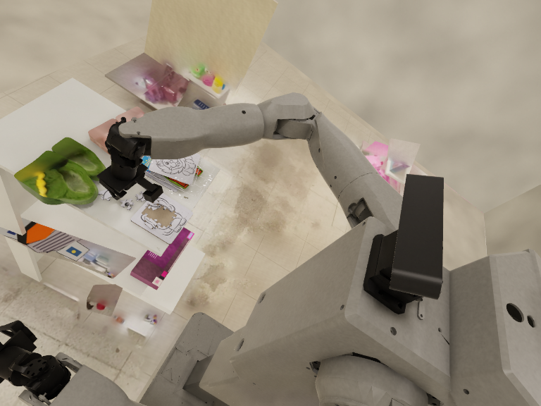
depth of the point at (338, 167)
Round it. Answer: approximately 0.72 metres
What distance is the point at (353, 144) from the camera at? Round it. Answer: approximately 0.76 metres
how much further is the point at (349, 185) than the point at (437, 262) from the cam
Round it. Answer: approximately 0.40 metres
